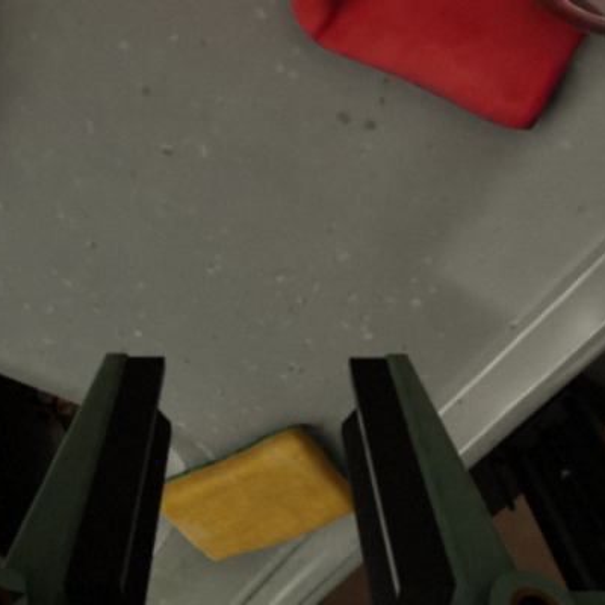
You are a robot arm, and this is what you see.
Along the direction of approach, how far does the spot at <524, 8> lie ahead of the tips?
~15.0 centimetres
gripper to the spot at <524, 8>: go left or go right?
right
Estimate the straight-line distance from the gripper tips to the spot at <449, 76>.
~17.3 centimetres
